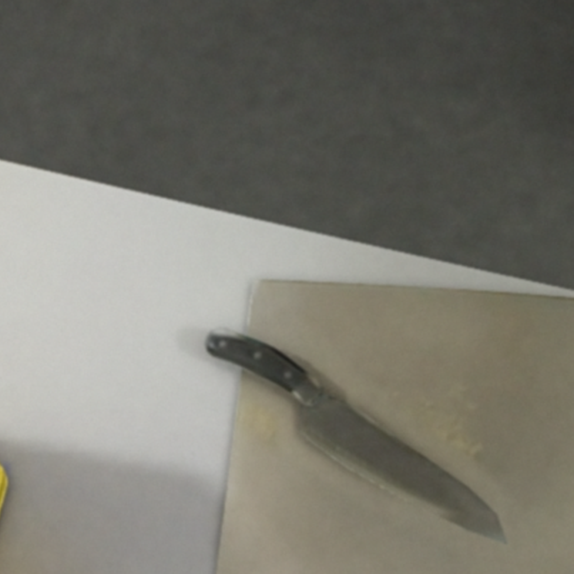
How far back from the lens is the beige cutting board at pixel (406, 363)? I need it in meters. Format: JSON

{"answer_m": 1.253}

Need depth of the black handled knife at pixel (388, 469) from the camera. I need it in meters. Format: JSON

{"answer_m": 1.195}

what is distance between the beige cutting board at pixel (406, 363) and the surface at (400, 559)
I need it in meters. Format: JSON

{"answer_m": 0.191}

